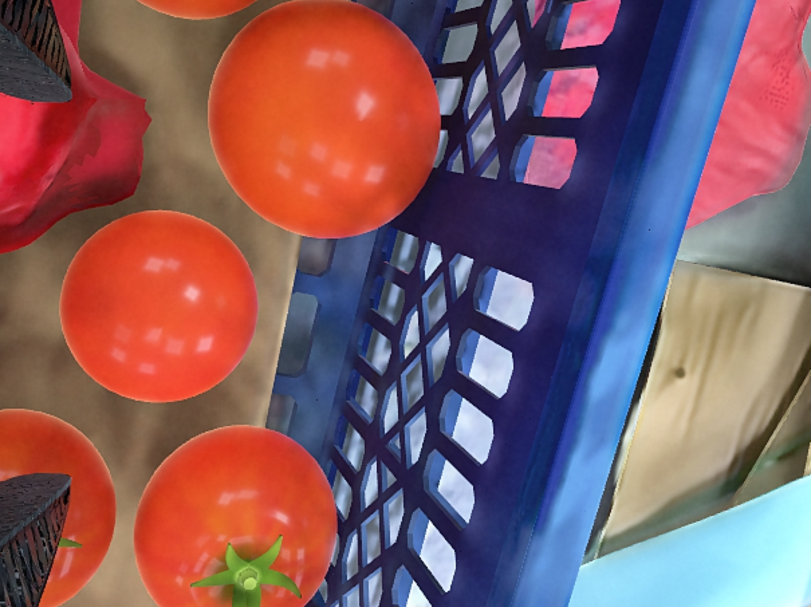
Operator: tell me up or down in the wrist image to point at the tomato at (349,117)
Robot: up
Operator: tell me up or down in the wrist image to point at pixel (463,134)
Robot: up
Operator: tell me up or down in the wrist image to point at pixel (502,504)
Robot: down
